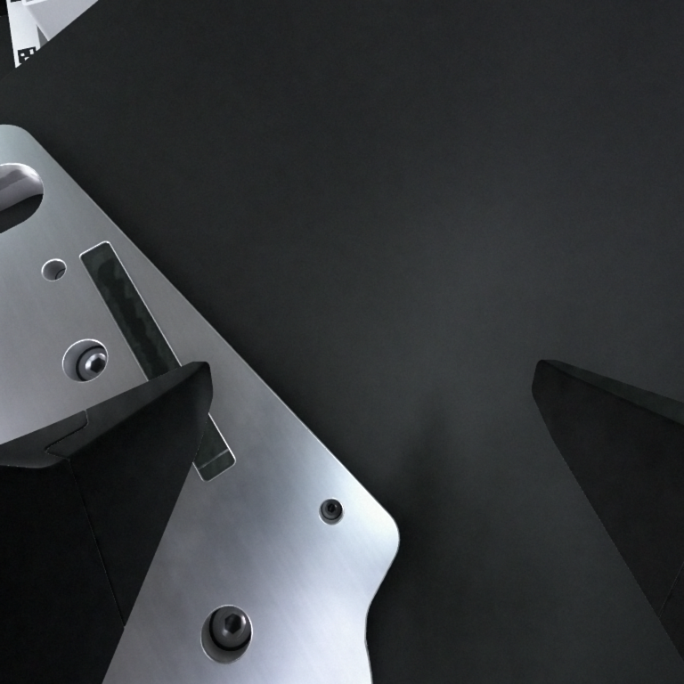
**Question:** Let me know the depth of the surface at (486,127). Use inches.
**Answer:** approximately 7.8 in

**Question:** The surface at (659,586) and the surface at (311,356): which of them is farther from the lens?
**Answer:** the surface at (311,356)

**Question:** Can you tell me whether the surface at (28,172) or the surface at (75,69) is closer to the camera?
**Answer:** the surface at (28,172)

